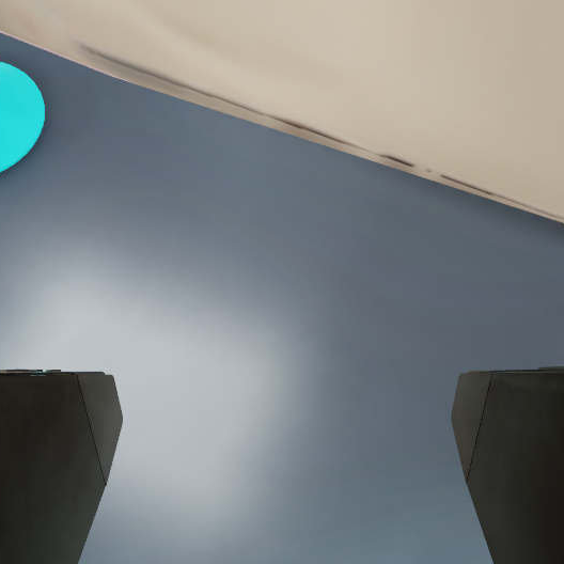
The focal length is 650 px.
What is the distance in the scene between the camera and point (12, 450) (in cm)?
7.8

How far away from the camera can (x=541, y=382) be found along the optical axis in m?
0.078

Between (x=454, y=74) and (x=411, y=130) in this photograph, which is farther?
(x=411, y=130)

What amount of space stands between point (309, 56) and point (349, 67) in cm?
1.7

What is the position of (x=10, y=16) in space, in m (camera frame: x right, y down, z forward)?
(-0.129, -0.126, 0.315)

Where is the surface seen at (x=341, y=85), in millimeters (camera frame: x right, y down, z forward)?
(24, -78, 260)

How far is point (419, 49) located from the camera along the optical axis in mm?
229

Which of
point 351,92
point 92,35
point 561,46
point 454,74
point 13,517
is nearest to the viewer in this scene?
point 13,517

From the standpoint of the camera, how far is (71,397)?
0.311 ft

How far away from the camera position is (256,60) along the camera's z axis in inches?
10.54

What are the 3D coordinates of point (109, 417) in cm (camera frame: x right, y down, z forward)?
(-2.9, 2.3, 11.3)

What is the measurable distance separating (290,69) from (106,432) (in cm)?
19.2

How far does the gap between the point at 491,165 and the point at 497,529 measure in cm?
19.5

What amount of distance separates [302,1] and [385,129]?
0.209ft

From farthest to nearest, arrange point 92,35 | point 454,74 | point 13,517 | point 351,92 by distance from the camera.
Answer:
point 92,35
point 351,92
point 454,74
point 13,517

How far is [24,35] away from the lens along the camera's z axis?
12.75 inches

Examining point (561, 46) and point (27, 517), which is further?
point (561, 46)

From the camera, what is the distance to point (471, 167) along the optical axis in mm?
268

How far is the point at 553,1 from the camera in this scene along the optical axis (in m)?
0.193

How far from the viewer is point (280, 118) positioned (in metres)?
0.293

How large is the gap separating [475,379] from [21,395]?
0.067 meters

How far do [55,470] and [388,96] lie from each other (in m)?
0.204
